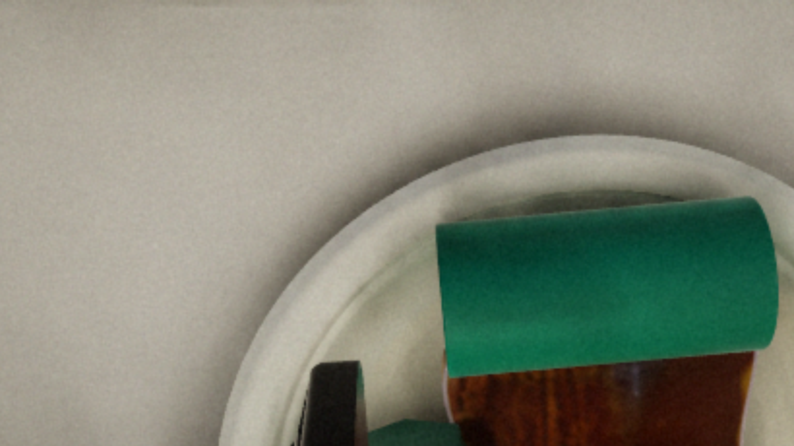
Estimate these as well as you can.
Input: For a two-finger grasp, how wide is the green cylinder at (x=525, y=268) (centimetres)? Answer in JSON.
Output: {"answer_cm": 2.8}
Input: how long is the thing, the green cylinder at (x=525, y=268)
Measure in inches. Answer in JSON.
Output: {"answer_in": 2.3}
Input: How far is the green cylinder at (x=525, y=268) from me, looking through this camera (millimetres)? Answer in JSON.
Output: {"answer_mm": 208}
